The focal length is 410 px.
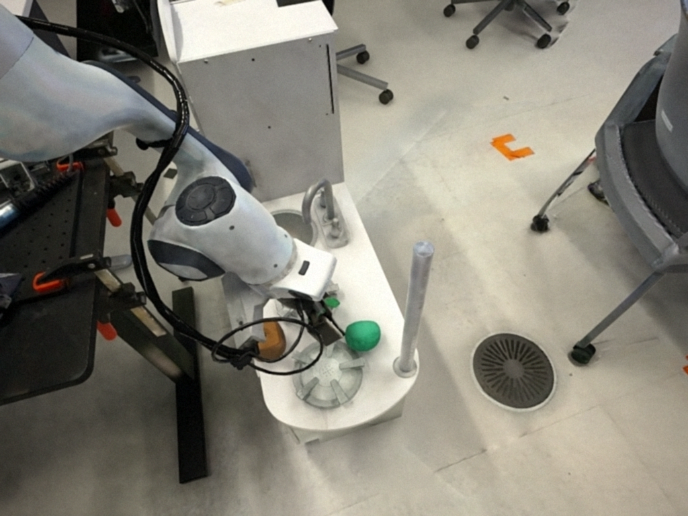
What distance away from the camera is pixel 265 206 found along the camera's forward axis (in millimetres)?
1040

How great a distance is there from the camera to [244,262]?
489mm

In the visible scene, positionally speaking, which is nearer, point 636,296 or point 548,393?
point 636,296

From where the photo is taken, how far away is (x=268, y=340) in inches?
30.29

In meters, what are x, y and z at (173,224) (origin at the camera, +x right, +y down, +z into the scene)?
(-0.198, -0.039, 0.479)

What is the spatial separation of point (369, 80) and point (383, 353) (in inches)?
60.61

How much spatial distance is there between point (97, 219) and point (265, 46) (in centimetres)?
42.3

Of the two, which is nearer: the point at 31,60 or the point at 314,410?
the point at 31,60

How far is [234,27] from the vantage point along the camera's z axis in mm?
798

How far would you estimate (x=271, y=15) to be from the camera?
2.688 ft

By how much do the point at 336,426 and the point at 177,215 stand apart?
467 millimetres

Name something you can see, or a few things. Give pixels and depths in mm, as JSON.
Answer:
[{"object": "tap spout", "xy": [329, 195], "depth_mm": 909}, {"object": "guest chair", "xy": [647, 199], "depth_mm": 962}, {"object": "grey office chair", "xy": [346, 72], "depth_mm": 1959}, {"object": "green ball", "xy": [369, 334], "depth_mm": 759}, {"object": "toy kitchen", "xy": [172, 50], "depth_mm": 725}]

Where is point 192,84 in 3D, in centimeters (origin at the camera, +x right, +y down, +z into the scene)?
(-28.1, -32.2, 76.6)

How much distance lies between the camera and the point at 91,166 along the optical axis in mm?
775

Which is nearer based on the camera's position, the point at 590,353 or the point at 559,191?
the point at 590,353

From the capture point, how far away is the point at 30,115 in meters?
0.344

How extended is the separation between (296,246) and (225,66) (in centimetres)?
42.2

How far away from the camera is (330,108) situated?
89.2 centimetres
